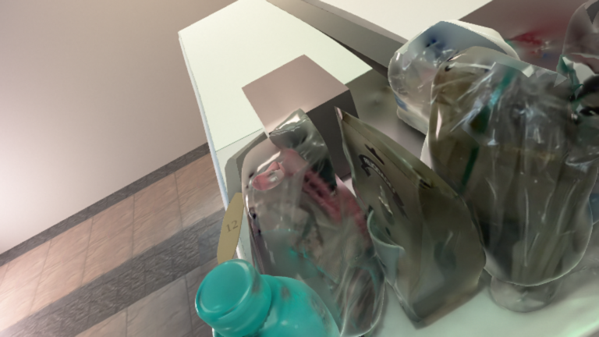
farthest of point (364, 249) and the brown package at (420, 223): point (364, 249)
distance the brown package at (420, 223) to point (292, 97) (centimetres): 29
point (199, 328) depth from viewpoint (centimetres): 184
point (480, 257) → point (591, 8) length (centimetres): 29
